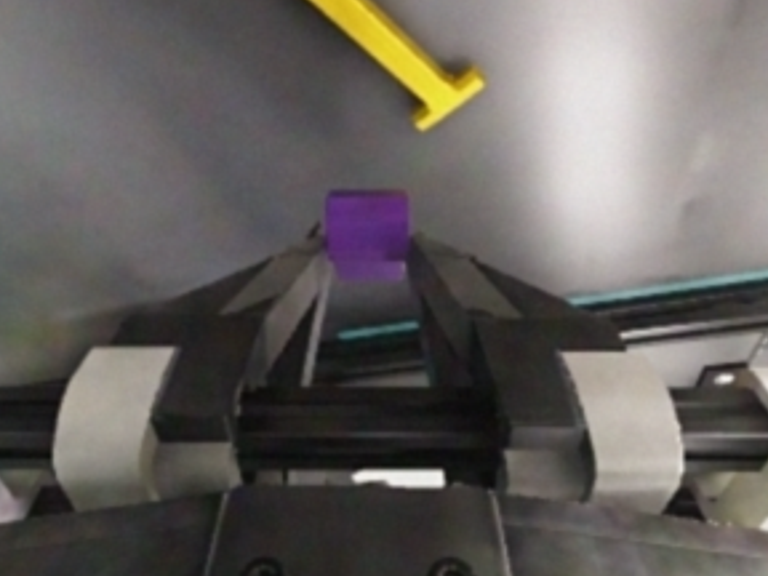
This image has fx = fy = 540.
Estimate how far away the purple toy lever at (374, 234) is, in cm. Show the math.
Actual span ≈ 2.1 cm
Edges: (326, 234), (407, 234)
Span in pixels = 407 - 326 = 81 px
Depth = focal length * actual span / span in pixels = 540 * 2.1 / 81 = 14.0 cm
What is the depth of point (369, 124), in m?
0.179
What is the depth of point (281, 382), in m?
0.127
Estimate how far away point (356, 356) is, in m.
0.302
